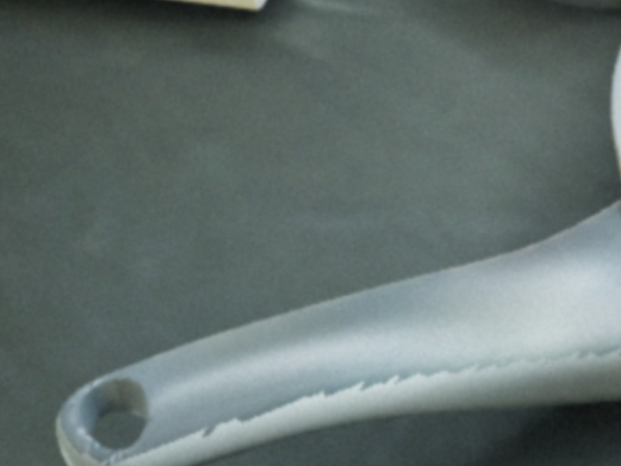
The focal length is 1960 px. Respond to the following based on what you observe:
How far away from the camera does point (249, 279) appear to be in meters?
0.323

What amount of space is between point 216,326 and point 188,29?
77mm

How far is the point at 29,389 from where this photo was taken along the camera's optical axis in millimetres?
312

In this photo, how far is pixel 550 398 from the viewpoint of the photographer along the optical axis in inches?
10.61

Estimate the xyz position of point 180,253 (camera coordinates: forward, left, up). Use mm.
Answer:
(330, 22, -3)

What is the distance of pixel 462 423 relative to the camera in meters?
0.297

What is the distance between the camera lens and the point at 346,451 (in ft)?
0.971

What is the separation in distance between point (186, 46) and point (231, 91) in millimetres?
17

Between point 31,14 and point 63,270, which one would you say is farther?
point 31,14

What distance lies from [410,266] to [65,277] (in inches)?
2.27

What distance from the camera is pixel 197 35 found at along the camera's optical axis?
36.9 cm

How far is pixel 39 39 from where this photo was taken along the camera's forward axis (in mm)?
374

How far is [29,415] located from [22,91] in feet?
0.258

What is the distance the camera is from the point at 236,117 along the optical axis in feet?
1.154

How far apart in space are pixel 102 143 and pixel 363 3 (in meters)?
0.058

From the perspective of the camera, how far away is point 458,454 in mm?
293

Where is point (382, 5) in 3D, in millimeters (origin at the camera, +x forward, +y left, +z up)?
(369, -14, 43)

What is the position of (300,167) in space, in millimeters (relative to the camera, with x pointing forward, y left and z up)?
(341, 2, 11)

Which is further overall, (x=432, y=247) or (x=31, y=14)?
(x=31, y=14)
